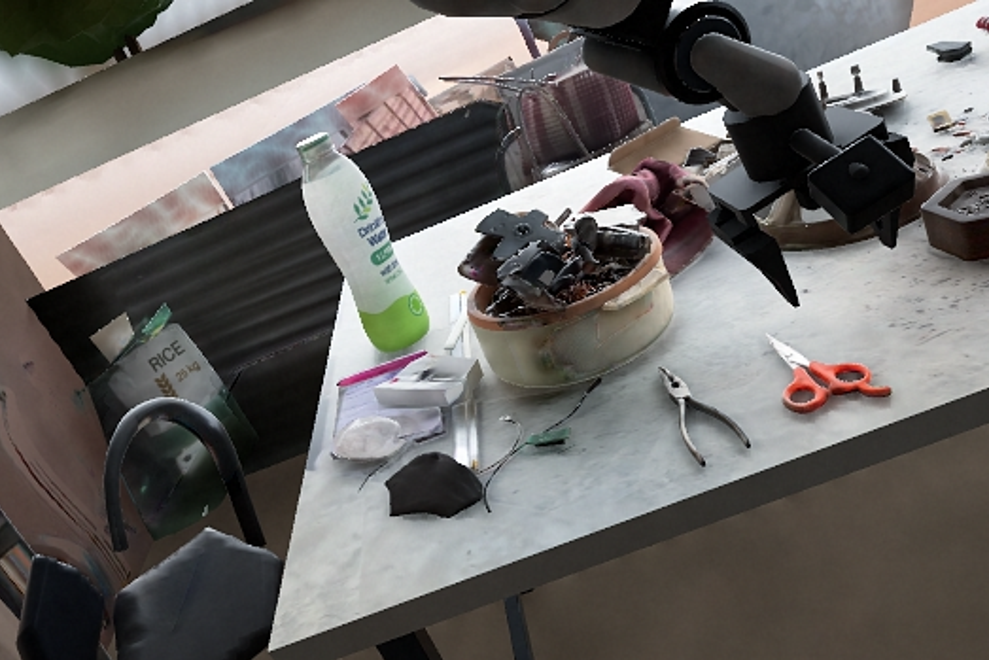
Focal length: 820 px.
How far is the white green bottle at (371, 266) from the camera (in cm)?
95.5
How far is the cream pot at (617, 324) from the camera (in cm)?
78.7
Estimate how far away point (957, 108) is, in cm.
99.1
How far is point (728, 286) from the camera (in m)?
0.83
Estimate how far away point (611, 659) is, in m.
1.48
